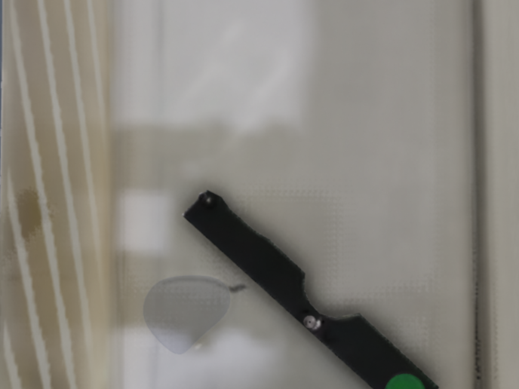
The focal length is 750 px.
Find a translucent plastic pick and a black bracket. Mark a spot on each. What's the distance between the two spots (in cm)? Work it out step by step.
Translucent plastic pick: pixel (170, 299), depth ≈ 15.6 cm
Black bracket: pixel (373, 359), depth ≈ 15.5 cm
Difference in the image plane ≈ 4.4 cm
Depth difference = 15.6 − 15.5 = 0.1 cm
Distance = √(difference in the image plane² + depth difference²) = √(4.4² + 0.1²) = 4.4 cm
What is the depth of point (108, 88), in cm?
15.5
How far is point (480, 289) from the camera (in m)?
0.157
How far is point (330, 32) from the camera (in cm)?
15.8
